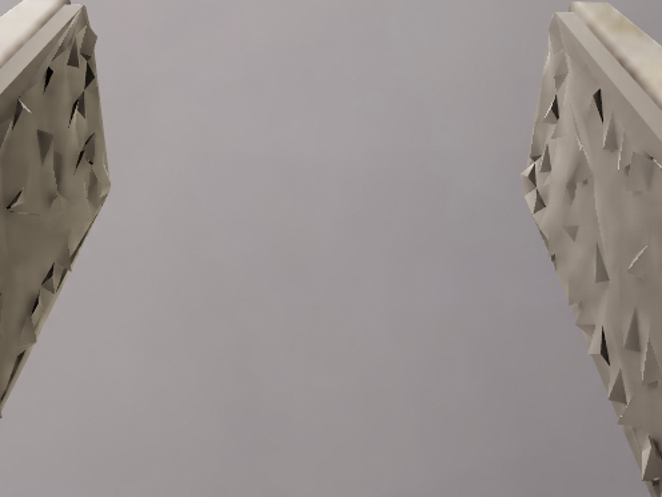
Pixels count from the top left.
From the viewpoint of this photo, the surface at [203, 394] is 26 cm away.
From the viewpoint of this photo, the surface at [394, 377] is 27 cm away.
From the viewpoint of this photo, the surface at [491, 279] is 27 cm away.
From the viewpoint of this photo, the surface at [514, 143] is 27 cm away.
From the viewpoint of this photo, the surface at [23, 122] is 7 cm away.
From the viewpoint of this photo, the surface at [40, 362] is 26 cm away.
